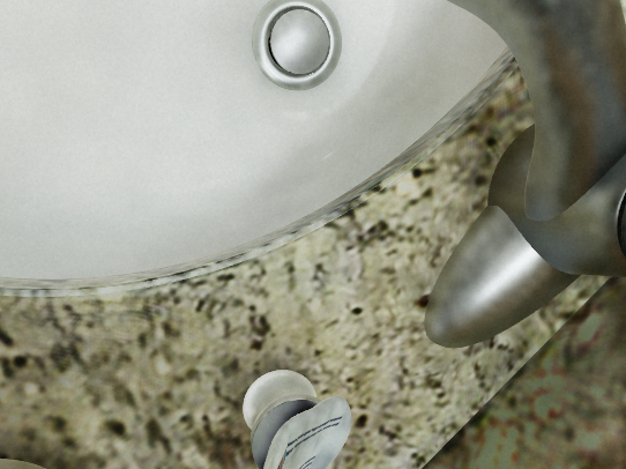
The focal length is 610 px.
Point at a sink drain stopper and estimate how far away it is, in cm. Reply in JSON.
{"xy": [292, 36], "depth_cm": 36.1}
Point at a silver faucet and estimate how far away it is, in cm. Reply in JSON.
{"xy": [568, 166], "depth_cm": 20.0}
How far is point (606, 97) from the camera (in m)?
0.18
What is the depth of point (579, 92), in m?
0.17
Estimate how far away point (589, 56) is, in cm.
16.5
